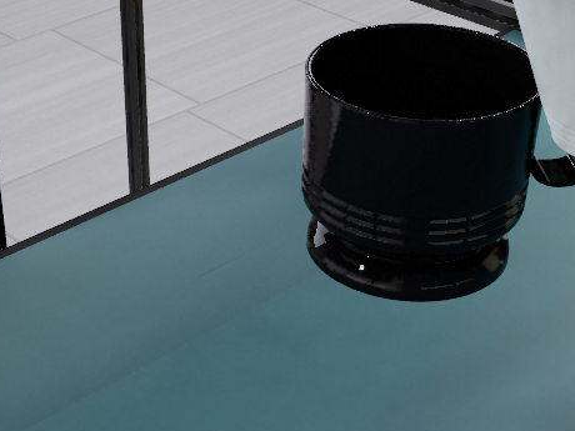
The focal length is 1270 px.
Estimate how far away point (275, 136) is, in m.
0.76
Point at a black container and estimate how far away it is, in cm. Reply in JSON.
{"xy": [438, 210], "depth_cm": 38.1}
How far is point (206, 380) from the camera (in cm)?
56.3
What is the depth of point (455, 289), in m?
0.40
